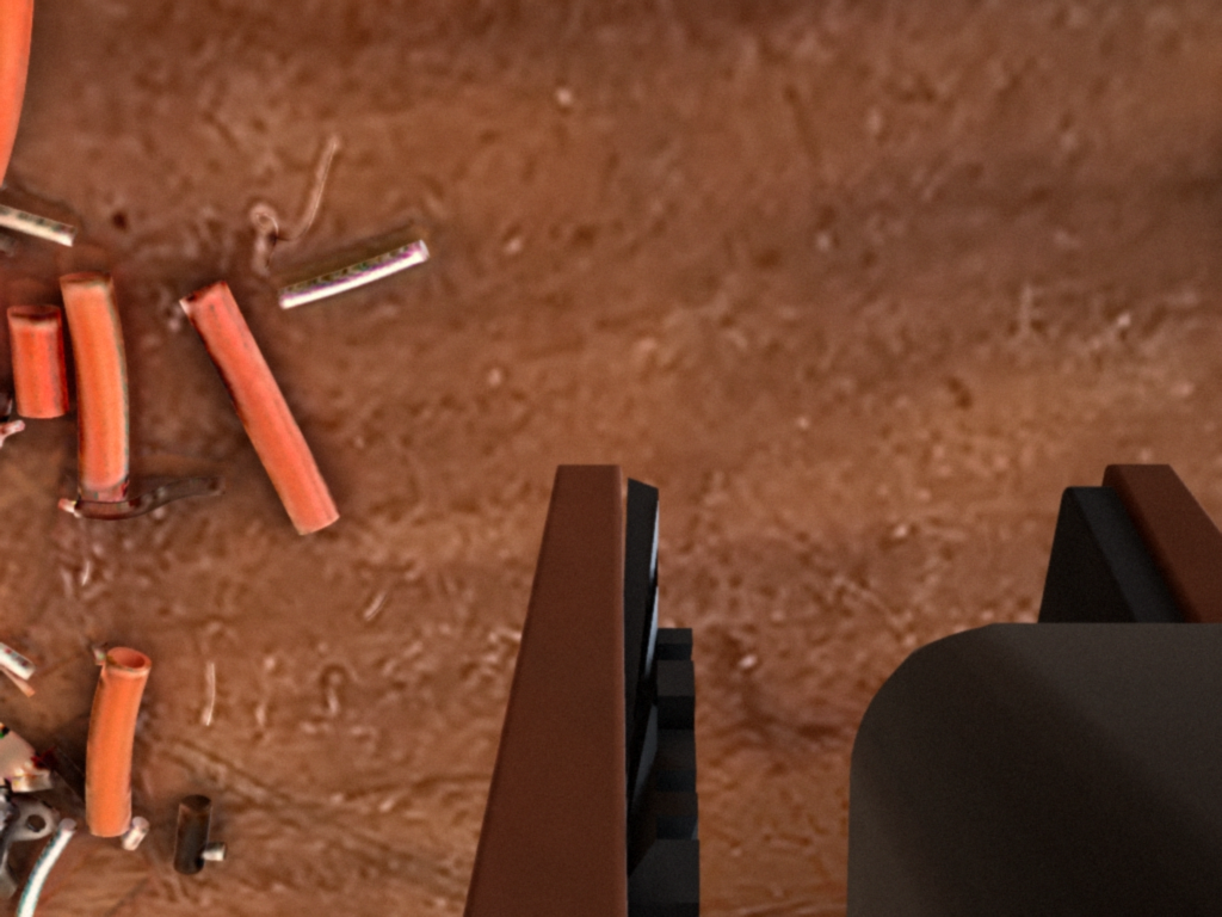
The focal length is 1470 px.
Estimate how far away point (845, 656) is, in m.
0.25
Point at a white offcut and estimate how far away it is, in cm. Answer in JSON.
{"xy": [318, 285], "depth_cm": 23.4}
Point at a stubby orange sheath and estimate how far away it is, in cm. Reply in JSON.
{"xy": [43, 358], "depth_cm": 23.8}
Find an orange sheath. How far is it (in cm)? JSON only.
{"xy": [107, 758], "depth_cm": 26.3}
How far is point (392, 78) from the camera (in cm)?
22.5
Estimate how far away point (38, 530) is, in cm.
25.7
